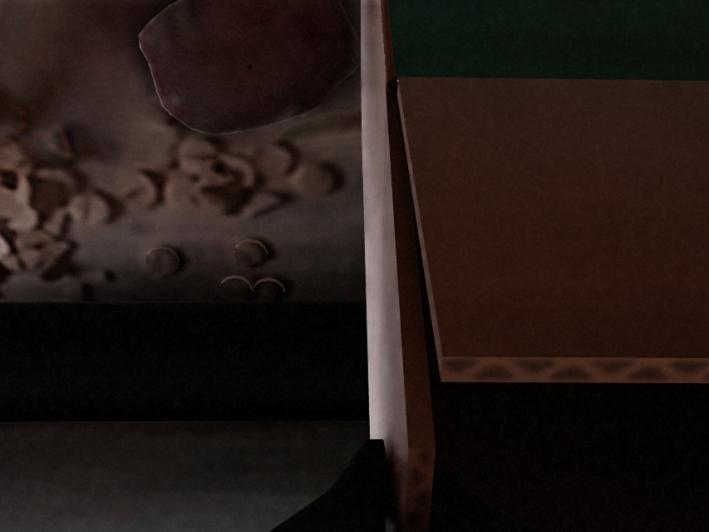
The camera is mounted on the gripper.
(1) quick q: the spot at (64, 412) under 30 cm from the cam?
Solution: No.
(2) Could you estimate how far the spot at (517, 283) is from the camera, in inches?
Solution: 3.6 in.
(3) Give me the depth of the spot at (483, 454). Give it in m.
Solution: 0.290 m.
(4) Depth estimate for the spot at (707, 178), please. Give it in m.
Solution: 0.116 m.
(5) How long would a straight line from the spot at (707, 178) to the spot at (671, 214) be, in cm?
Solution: 1.3 cm.
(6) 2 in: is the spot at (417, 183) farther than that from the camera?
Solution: Yes.
